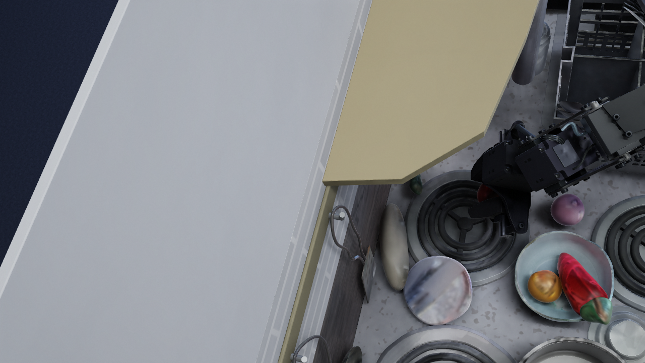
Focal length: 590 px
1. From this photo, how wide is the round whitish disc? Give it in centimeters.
7.1
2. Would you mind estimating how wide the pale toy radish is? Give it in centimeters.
2.9
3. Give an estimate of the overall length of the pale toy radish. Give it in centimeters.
9.5
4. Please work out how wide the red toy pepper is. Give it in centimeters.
3.2
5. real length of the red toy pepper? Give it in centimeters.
7.5
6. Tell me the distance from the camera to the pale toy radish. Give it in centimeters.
63.2
